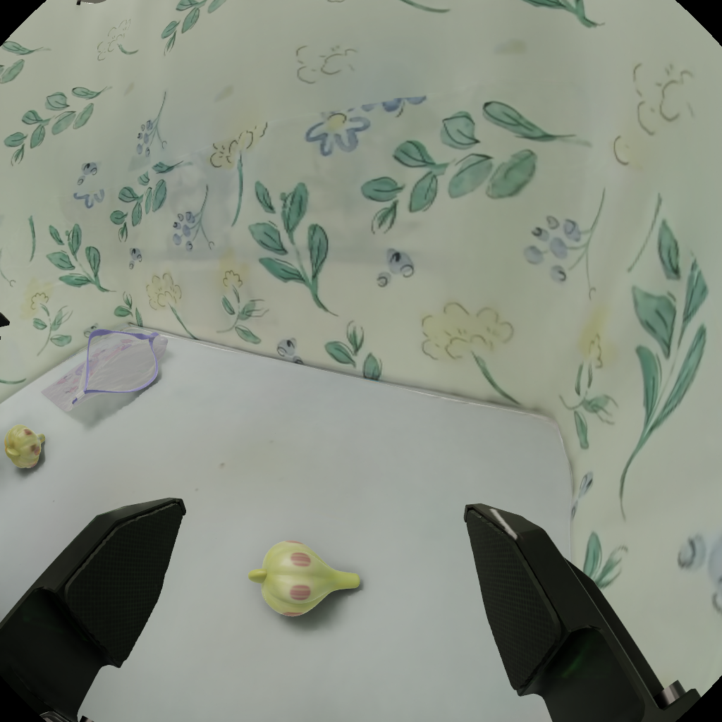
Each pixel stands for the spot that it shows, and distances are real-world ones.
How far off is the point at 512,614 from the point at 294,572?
186 millimetres

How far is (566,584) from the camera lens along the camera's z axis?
39mm

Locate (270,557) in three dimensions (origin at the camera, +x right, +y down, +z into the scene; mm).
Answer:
(-65, 141, 203)

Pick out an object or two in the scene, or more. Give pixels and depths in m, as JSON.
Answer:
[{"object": "yellow-green garlic bulb", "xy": [280, 573], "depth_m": 0.188}, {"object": "clear zipper bag", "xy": [115, 374], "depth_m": 0.504}]

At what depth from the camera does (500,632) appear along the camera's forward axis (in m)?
0.05

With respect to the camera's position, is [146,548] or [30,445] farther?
[30,445]

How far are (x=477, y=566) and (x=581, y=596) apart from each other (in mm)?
38

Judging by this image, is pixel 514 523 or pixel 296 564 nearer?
pixel 514 523

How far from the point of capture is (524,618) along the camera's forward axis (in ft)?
0.14

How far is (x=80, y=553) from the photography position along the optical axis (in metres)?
0.04

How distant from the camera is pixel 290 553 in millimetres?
200

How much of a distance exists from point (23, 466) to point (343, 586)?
0.46 meters

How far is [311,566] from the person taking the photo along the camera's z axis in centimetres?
19.7

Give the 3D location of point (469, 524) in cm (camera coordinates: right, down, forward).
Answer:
(3.0, 4.5, 7.9)

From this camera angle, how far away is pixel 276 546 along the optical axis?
0.690 feet

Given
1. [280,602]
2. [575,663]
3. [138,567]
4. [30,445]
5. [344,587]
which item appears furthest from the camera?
[30,445]

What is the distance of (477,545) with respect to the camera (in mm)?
72
